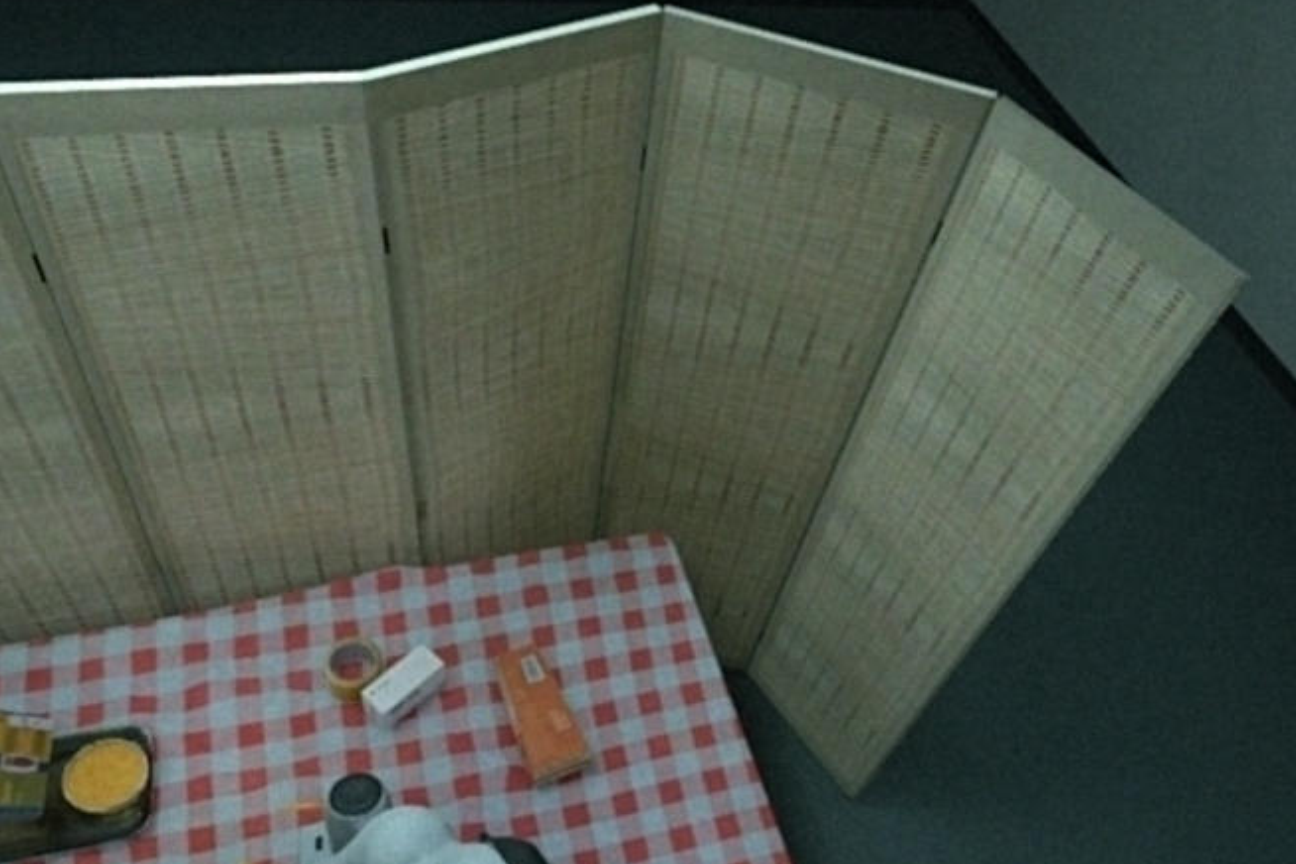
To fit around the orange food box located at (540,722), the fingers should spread 0.10 m.
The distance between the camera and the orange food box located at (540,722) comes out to 1.81 m.
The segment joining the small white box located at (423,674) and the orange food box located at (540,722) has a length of 0.22 m.
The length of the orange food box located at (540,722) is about 0.24 m.
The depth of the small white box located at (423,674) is 1.83 m.
